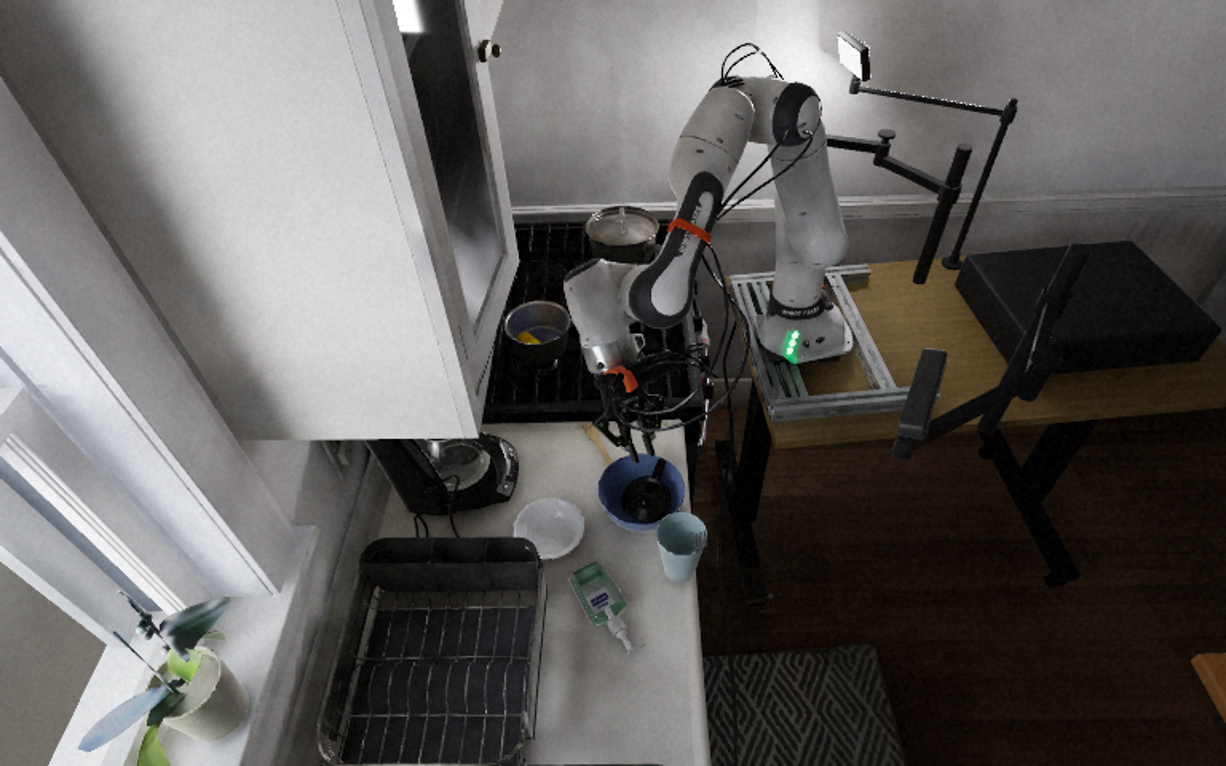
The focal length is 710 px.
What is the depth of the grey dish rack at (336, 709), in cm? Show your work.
Physical span ≈ 33.0 cm
Edges: (334, 659), (541, 659)
Span in the image = 541 - 334 = 207 px
Distance from the camera = focal length · physical span / span in the image = 710 · 33.0 / 207 = 113.2 cm
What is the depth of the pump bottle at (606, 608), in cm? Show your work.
Physical span ≈ 17.7 cm
Edges: (583, 566), (631, 654)
Span in the image = √((631 - 583)² + (654 - 566)²) = 100 px
Distance from the camera = focal length · physical span / span in the image = 710 · 17.7 / 100 = 125.7 cm
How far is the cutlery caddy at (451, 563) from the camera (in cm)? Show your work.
Physical span ≈ 29.8 cm
Edges: (362, 565), (537, 563)
Span in the image = √((537 - 362)² + (565 - 563)²) = 175 px
Distance from the camera = focal length · physical span / span in the image = 710 · 29.8 / 175 = 120.9 cm
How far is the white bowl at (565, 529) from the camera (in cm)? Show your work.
Physical span ≈ 13.0 cm
Edges: (528, 505), (575, 547)
Span in the image = √((575 - 528)² + (547 - 505)²) = 63 px
Distance from the camera = focal length · physical span / span in the image = 710 · 13.0 / 63 = 146.5 cm
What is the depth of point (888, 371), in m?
1.671
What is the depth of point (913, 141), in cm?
202.6
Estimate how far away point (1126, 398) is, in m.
1.633
